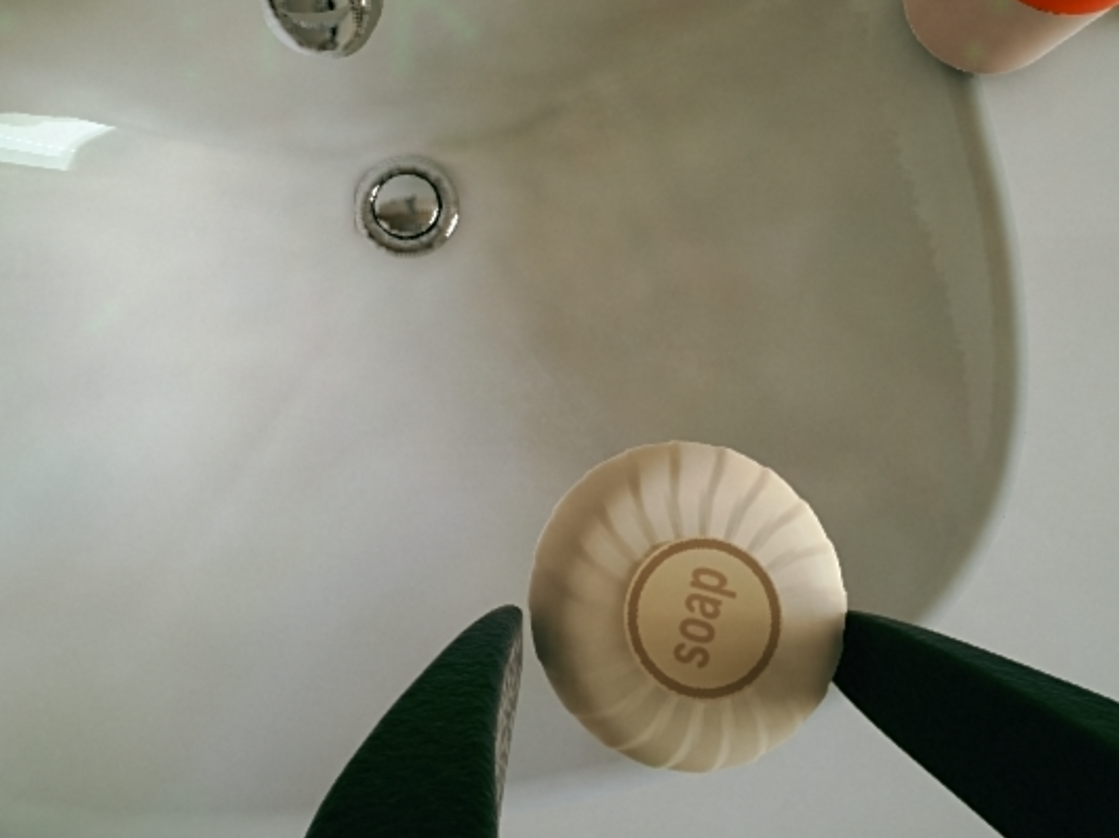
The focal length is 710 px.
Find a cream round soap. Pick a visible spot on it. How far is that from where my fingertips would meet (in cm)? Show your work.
Where the fingertips would meet: at (686, 645), depth ≈ 14.1 cm
Cream round soap: at (744, 601), depth ≈ 12.9 cm
Forward = object depth - fingertip depth = 12.9 - 14.1 = -1.2 cm
Right of the fingertips ≈ 0.8 cm
Down from the fingertips ≈ -1.3 cm
Straight-line distance = sqrt(forward^2 + right^2 + down^2) = sqrt((-1.2)^2 + 0.8^2 + (-1.3)^2) = 1.9 cm
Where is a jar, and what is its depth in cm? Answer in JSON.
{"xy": [983, 20], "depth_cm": 21.2}
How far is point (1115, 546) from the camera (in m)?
0.22
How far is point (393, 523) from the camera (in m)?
0.30
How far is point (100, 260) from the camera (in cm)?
31.5
